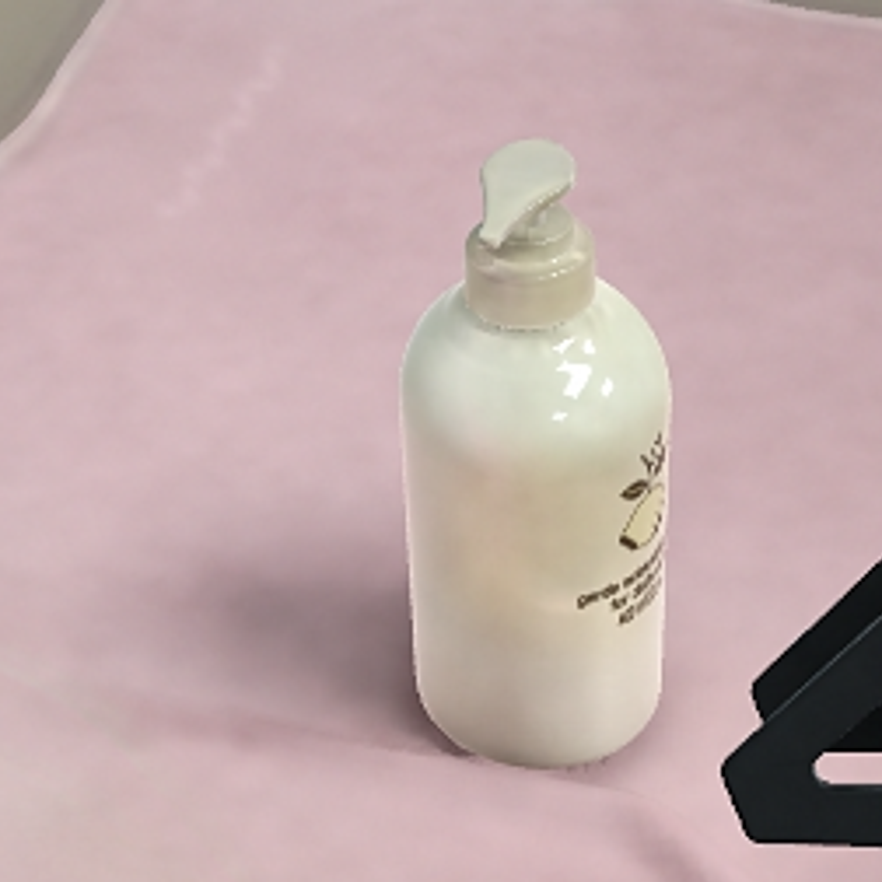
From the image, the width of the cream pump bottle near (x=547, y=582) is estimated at 2.7 in.
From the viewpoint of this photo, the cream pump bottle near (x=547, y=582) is 33.6 in away.
